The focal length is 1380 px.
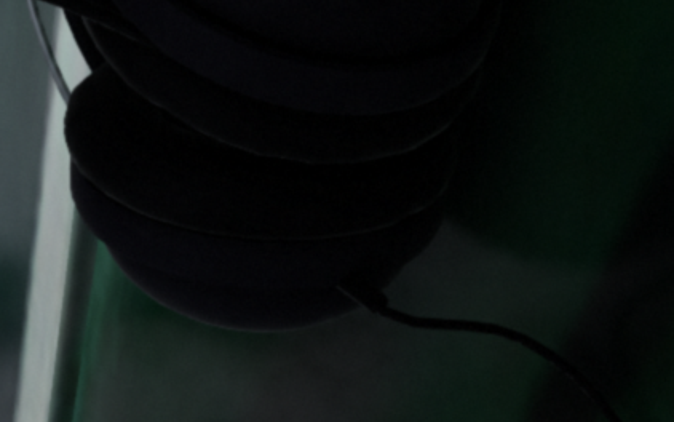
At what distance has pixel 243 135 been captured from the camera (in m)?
0.318

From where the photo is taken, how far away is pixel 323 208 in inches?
13.12

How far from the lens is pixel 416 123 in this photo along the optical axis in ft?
1.083

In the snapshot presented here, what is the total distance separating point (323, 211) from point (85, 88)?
7.8cm

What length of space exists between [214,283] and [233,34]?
0.068m

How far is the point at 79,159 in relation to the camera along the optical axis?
352mm

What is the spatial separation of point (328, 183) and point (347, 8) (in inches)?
1.84

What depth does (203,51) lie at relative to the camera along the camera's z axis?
12.14 inches

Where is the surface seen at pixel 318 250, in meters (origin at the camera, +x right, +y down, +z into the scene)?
(-0.004, 0.010, 0.340)

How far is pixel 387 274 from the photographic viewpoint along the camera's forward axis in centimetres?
36.7

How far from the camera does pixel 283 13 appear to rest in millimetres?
305

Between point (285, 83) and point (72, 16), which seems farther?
point (72, 16)

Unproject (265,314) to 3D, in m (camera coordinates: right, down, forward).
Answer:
(-0.018, 0.026, 0.355)

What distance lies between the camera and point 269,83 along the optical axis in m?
0.309

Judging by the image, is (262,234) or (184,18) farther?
(262,234)

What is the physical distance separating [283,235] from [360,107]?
0.040 m

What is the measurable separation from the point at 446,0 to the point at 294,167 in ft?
0.176

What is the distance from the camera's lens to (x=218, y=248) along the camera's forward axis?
0.338m

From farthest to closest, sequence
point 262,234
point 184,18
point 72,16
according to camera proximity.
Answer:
point 72,16 → point 262,234 → point 184,18

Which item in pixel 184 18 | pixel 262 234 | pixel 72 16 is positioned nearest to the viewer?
pixel 184 18

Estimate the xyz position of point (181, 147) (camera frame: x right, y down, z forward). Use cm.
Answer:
(-3.7, -1.5, 33.8)

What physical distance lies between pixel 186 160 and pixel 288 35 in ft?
0.147
